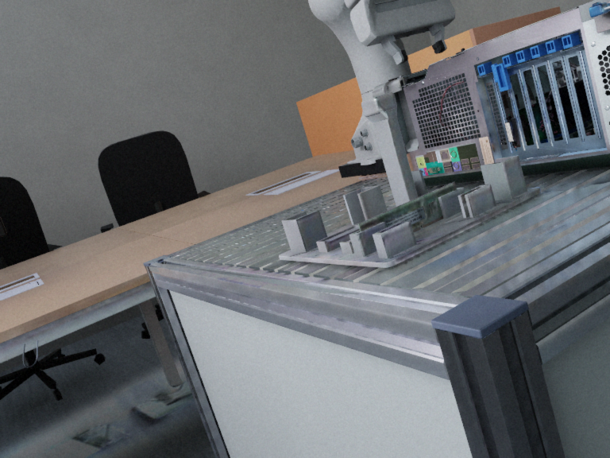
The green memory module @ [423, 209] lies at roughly 58.1 cm from the camera.
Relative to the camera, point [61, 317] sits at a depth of 125.4 cm.
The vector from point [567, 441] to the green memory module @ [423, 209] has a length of 26.6 cm.
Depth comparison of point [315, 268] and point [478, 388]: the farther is point [315, 268].
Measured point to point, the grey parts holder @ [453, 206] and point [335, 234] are 12.9 cm apart.
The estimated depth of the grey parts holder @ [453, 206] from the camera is 59.6 cm.
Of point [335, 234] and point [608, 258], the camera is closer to point [608, 258].
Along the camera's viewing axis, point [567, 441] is 37.5 cm out.
